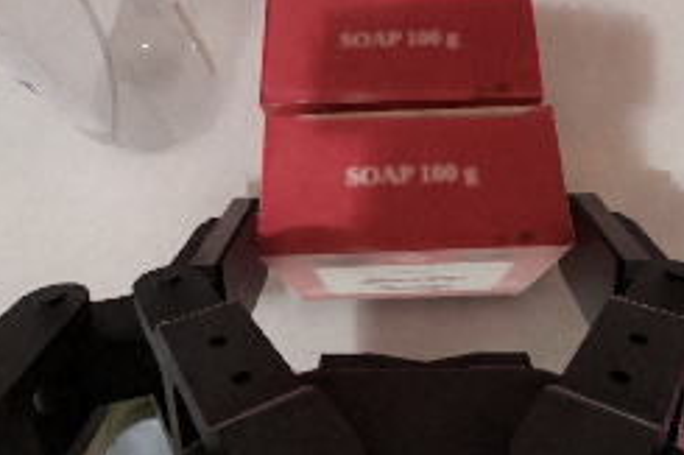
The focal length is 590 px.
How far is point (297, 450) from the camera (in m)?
0.060
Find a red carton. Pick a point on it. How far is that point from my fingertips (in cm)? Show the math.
Where the fingertips would meet: pixel (412, 226), depth ≈ 15.4 cm
Red carton: pixel (319, 233), depth ≈ 13.5 cm
Ahead = object depth − fingertip depth = 13.5 − 15.4 = -1.9 cm
Right of the fingertips ≈ -2.2 cm
Down from the fingertips ≈ -0.1 cm
Straight-line distance = √(ahead² + right² + down²) = √((-1.9)² + (-2.2)² + (-0.1)²) = 2.9 cm
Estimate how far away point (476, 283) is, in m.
0.174
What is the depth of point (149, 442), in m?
1.234
